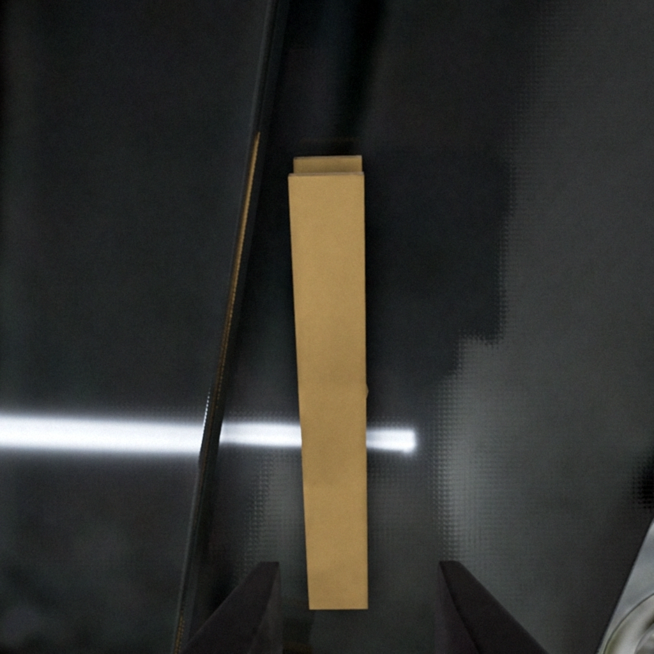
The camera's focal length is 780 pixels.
Report the depth difference of the clothespin at (343,495) with respect to pixel (264,45).
=> 3.1 centimeters.
How much distance separates the camera from pixel (465,119)?
=> 12.0 centimeters.
Tell me the distance between pixel (465,119) and the clothespin at (343,495).
=> 6.3 centimeters.
